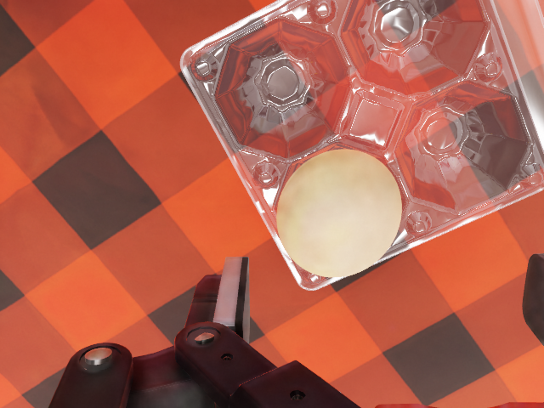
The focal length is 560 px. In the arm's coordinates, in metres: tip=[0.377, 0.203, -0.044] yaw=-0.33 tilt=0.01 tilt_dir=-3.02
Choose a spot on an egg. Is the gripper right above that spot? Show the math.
Egg: pixel (348, 216)
Going straight down, the gripper lands at: (371, 248)
Gap right in the picture ≈ -0.008 m
Gap up in the picture ≈ 0.011 m
Picture right, in the arm's axes = (cos(yaw), sin(yaw)) = (cos(-0.33), sin(-0.33)) = (0.946, -0.324)
Picture up, in the arm's axes = (-sin(yaw), cos(yaw)) = (0.324, 0.946)
Move = gap right × picture right + gap up × picture up = -0.008 × (0.946, -0.324) + 0.011 × (0.324, 0.946) = (-0.004, 0.013) m
Target = tip + move = (0.377, 0.203) + (-0.004, 0.013) = (0.373, 0.216) m
Length of the move = √((-0.004)² + 0.013²) = 0.014 m
Lined up (within 0.02 m)? 0.014 < 0.02, so yes
